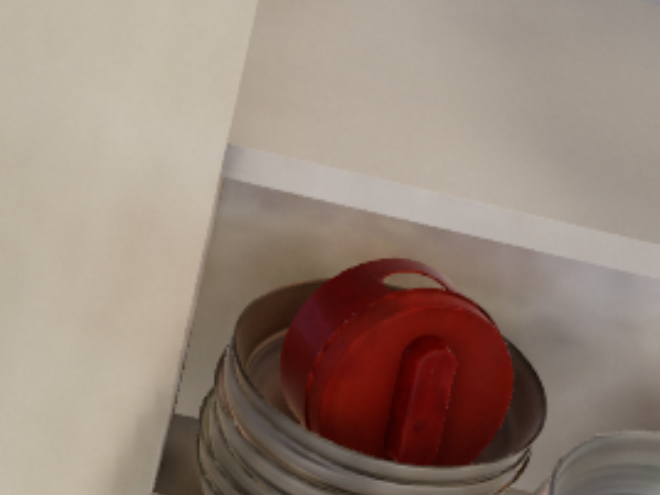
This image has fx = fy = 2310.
Which has the lower depth value, point (469, 424) or point (456, 188)? point (456, 188)
What's the spatial distance between the red lid at pixel (355, 358) and point (469, 424), in metres? Roughly is fine. Number only. 0.1
Which is nearest the camera out of point (333, 158) and point (419, 459)? point (333, 158)
Who is nearer to the camera, point (589, 6) or point (641, 267)? point (641, 267)
how far is it point (469, 432) to point (333, 158)
(in metres) Roughly is fine. Number only. 0.3
Along the viewing direction, how far away is the red lid at pixel (355, 358), in metres? Roughly is fine. Number only. 1.3
Can you tell how far point (469, 432) is from the camera, in metres? Roughly is fine. Number only. 1.3
What's the as-the-crow-flies distance from point (419, 459) to point (456, 188), in metres? Roughly is fine. Number only. 0.3
